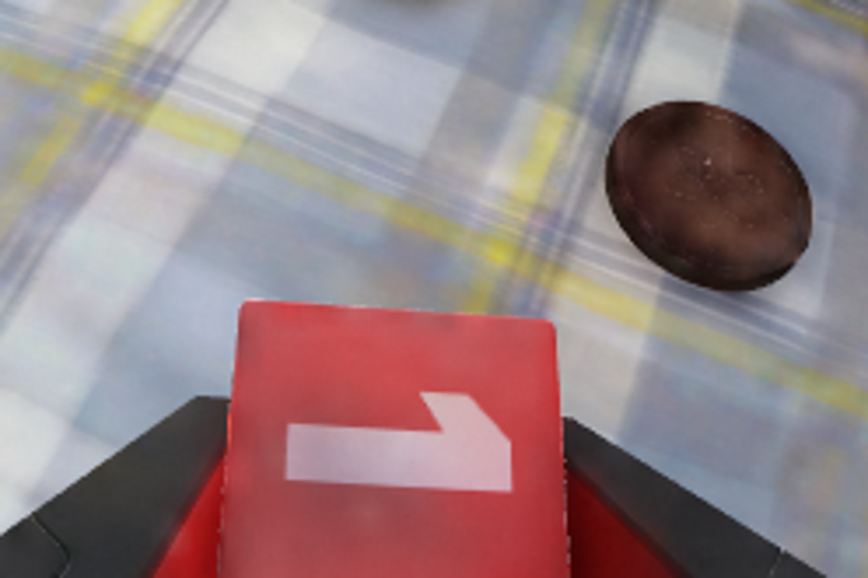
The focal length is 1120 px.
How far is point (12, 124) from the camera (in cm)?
22.2
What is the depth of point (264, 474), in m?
0.093
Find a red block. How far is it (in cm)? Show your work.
Position in the image: (369, 422)
Opposite edges: (224, 487), (566, 508)
Apparent span = sqrt((566 - 224)**2 + (508 - 487)**2) = 343 px
Physical span ~ 2.9 cm
Depth = focal length * physical span / apparent span = 1120 * 2.9 / 343 = 9.5 cm
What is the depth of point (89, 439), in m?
0.189
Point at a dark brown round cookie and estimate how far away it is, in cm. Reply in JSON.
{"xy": [691, 197], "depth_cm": 21.4}
